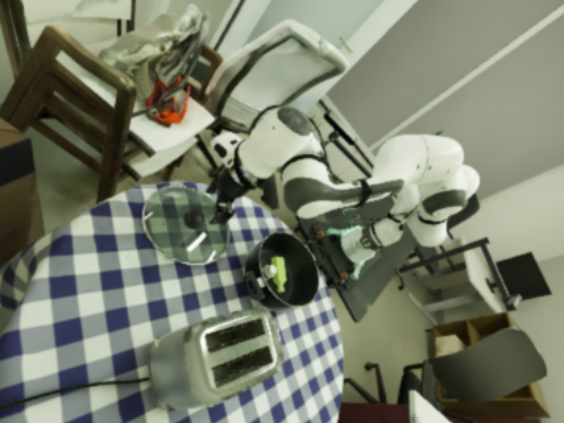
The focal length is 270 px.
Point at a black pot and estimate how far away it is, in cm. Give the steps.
Location: (297, 290)
Opposite edges: (272, 310), (291, 234)
Apparent span = sqrt((291 - 272)**2 + (310 - 234)**2) = 78 px
True span ~ 26.1 cm
Depth = focal length * true span / apparent span = 270 * 26.1 / 78 = 90.3 cm
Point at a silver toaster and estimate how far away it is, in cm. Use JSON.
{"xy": [204, 349], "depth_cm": 47.1}
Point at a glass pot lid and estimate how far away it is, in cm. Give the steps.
Location: (168, 211)
Opposite edges: (160, 188), (210, 263)
Apparent span = sqrt((210 - 160)**2 + (263 - 188)**2) = 90 px
True span ~ 24.6 cm
Depth = focal length * true span / apparent span = 270 * 24.6 / 90 = 73.8 cm
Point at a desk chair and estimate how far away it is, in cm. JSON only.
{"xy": [515, 356], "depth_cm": 162.5}
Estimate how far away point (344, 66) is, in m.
1.165
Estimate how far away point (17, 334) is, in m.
0.458
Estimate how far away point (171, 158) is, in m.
1.229
